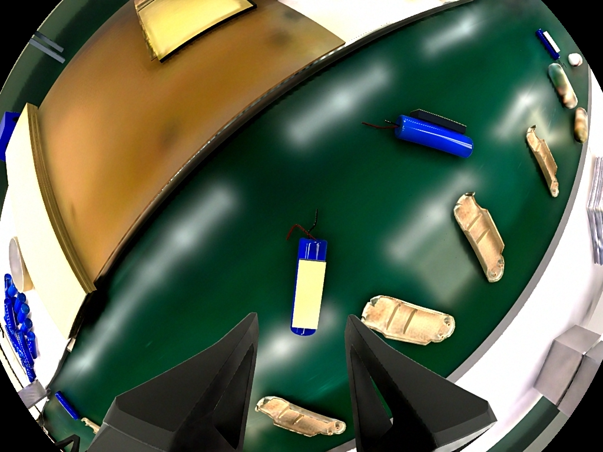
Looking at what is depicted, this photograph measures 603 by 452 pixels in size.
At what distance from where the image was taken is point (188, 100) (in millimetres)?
138

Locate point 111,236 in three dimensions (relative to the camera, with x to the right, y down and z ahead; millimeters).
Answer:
(-158, 9, 143)

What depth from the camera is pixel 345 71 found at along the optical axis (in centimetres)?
15.4

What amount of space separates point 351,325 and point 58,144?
0.336m

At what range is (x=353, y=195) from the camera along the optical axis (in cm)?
15.8

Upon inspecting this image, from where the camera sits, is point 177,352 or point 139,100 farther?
point 177,352

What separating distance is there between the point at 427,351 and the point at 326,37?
28.1cm

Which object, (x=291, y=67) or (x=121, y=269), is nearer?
(x=291, y=67)

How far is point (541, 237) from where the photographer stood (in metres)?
0.158

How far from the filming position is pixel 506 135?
0.507 feet

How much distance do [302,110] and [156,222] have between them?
0.479 feet

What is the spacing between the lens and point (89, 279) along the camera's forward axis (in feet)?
0.470

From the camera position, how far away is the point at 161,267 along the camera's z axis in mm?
161

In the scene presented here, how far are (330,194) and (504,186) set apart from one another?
0.178 metres

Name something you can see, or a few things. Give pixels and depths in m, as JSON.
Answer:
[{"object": "cardboard sheet", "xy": [181, 103], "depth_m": 0.139}]

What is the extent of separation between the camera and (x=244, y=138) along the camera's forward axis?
0.157 metres

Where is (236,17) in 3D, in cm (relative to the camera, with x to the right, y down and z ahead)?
(-5.8, -18.5, 13.5)
